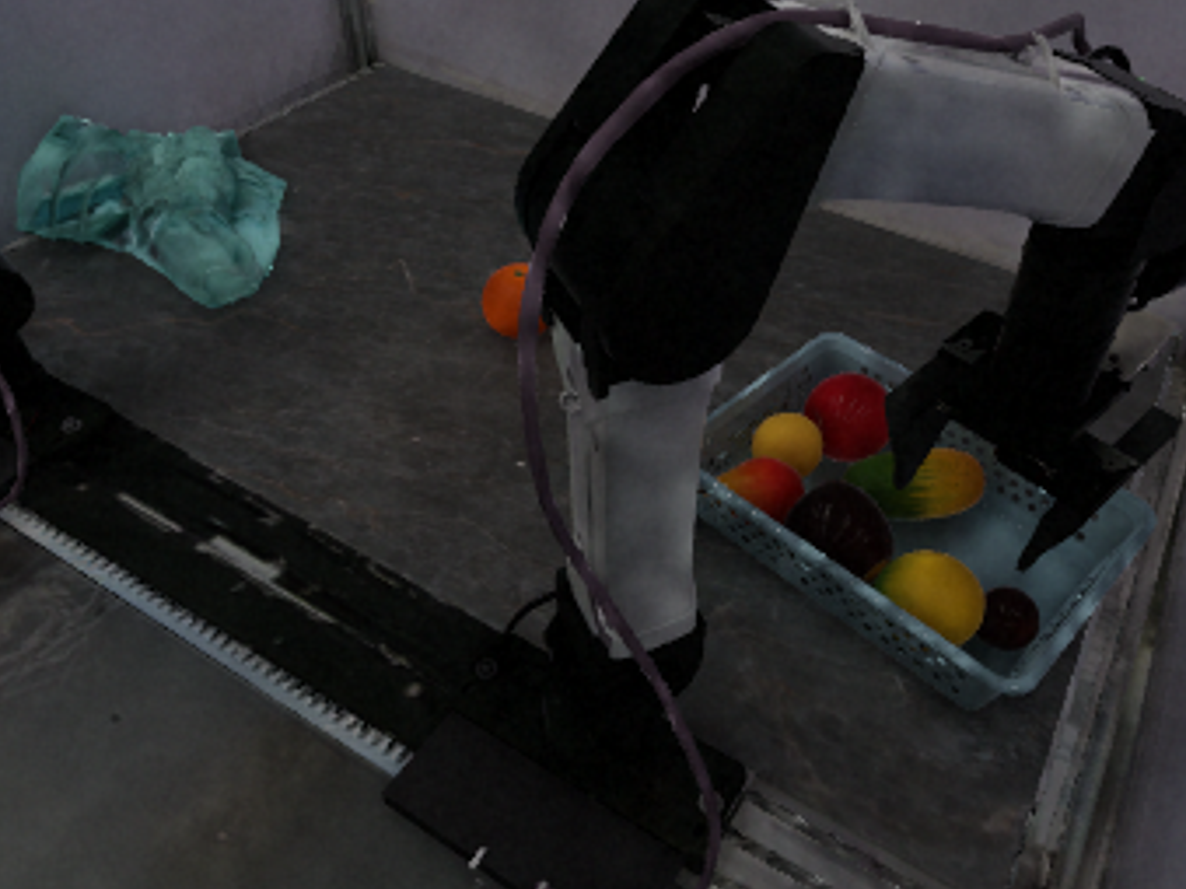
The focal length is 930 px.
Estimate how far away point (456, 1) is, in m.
1.296
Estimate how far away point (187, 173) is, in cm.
102.2
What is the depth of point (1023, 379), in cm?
52.6
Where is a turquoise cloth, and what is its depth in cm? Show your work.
Position in the image: (155, 215)
Opposite edges: (38, 145), (279, 242)
Size in the image = √((279 − 38)² + (242 − 145)²) = 260 px
Actual size ≈ 28.9 cm
Distance from the camera = focal length × actual size ÷ size in the image = 930 × 28.9 ÷ 260 = 103.4 cm
